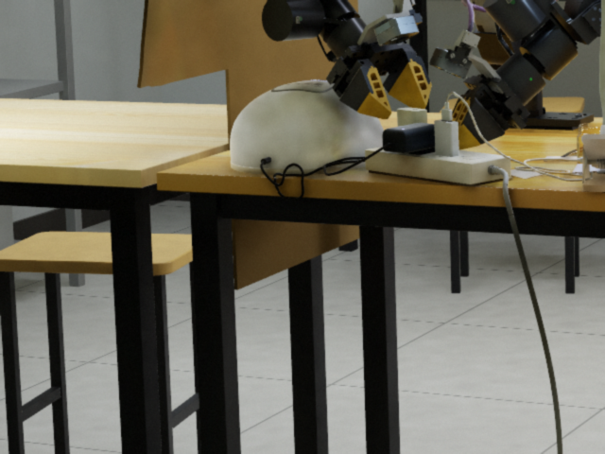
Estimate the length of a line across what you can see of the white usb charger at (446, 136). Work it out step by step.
Real size: about 6.7 cm
Edges: (445, 102), (447, 156)
Size in pixels = sqrt((447 - 445)^2 + (156 - 102)^2) = 54 px
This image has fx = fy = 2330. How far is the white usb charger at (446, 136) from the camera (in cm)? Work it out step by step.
Depth = focal length * real size / size in pixels = 2330 * 6.7 / 54 = 289.1 cm
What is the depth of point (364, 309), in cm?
352.2
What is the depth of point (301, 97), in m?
2.995
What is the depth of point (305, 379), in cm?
357.3
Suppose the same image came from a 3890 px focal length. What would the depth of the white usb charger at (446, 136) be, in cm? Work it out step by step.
Depth = focal length * real size / size in pixels = 3890 * 6.7 / 54 = 482.6 cm
